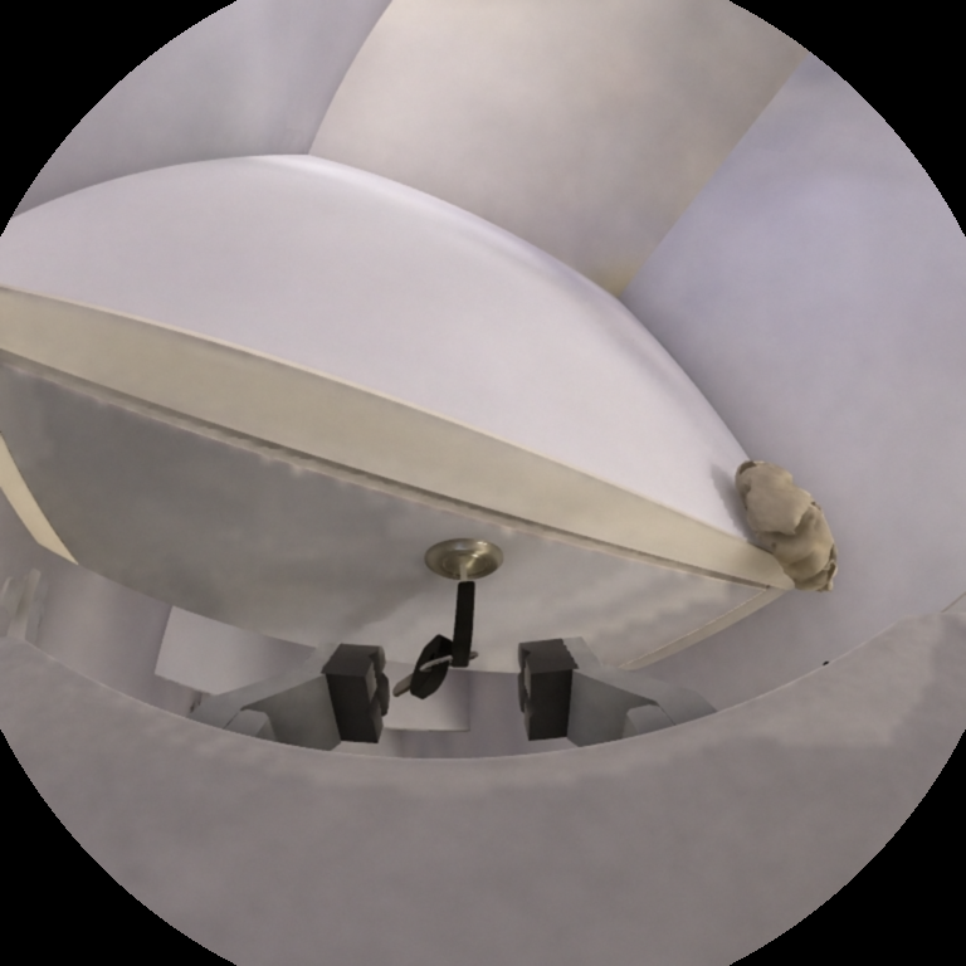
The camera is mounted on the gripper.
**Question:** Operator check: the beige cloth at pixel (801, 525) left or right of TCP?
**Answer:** Right.

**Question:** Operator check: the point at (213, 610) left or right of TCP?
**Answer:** Left.

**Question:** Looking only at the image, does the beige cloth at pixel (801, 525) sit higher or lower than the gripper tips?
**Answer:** Higher.

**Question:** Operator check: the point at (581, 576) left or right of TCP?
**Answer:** Right.

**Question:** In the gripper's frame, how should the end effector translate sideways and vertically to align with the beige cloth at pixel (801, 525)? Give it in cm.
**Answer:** Right: 14.6 centimeters, then up: 2.5 centimeters.

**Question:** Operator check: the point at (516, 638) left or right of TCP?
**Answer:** Right.

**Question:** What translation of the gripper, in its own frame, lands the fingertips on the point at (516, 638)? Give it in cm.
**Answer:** Right: 3.1 centimeters, then down: 4.3 centimeters, then forward: 10.5 centimeters.

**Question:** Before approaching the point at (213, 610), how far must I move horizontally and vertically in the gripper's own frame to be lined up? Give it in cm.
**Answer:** Left: 13.8 centimeters, then down: 2.9 centimeters.

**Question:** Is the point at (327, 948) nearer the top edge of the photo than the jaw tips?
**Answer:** No.

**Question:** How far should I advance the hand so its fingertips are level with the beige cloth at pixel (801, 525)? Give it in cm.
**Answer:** 3.0 centimeters.

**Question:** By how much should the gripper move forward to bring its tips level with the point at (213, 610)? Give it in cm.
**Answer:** 8.5 centimeters.

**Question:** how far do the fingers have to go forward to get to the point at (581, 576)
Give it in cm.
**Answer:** 5.5 centimeters.

